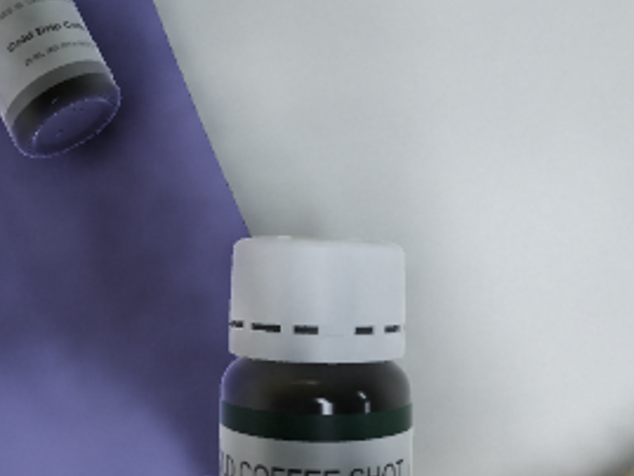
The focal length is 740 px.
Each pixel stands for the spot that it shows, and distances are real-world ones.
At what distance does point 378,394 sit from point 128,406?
0.083 metres

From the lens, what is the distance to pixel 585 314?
5.47 inches

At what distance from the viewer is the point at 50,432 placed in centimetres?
14.9

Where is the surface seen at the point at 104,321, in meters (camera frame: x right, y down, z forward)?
(-0.044, 0.018, 0.149)

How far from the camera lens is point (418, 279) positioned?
0.470 feet

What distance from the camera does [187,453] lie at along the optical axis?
145 millimetres

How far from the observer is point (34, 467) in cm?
14.9

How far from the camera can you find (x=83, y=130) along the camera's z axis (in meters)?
0.147

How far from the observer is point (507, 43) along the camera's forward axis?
0.143 metres

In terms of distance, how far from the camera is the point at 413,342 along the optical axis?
0.469 feet

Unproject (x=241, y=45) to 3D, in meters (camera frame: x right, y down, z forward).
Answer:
(-0.016, -0.040, 0.150)

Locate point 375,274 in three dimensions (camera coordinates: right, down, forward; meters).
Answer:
(0.007, 0.004, 0.083)

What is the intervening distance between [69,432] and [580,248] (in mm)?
112

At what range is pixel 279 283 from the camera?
81mm
